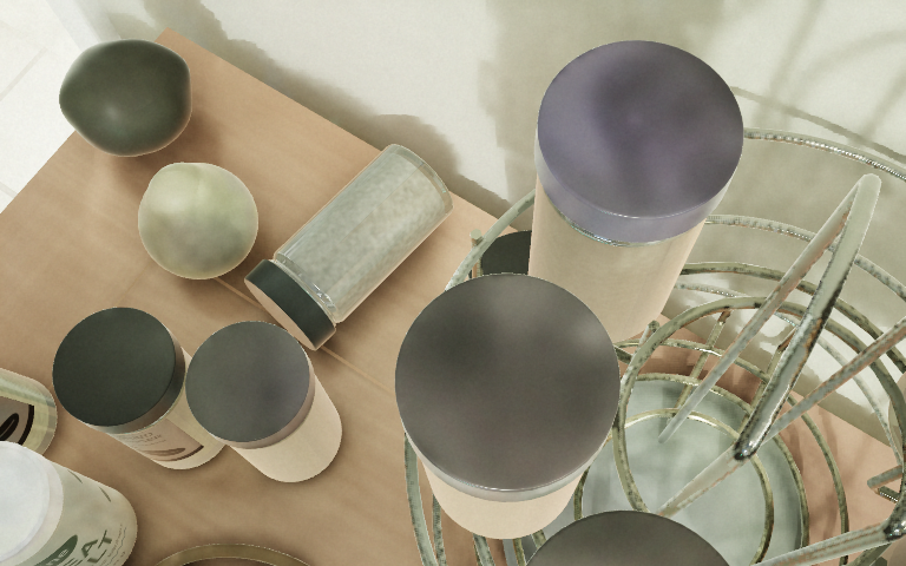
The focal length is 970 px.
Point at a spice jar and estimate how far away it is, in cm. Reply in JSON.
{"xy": [107, 367], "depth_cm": 34.4}
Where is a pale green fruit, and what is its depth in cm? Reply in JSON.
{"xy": [202, 202], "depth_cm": 40.3}
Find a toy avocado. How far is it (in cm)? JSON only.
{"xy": [139, 100], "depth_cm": 43.4}
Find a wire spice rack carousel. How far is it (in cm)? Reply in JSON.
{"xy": [706, 484], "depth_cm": 18.9}
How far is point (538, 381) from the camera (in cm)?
18.8
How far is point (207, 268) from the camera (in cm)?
42.2
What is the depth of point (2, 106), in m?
1.507
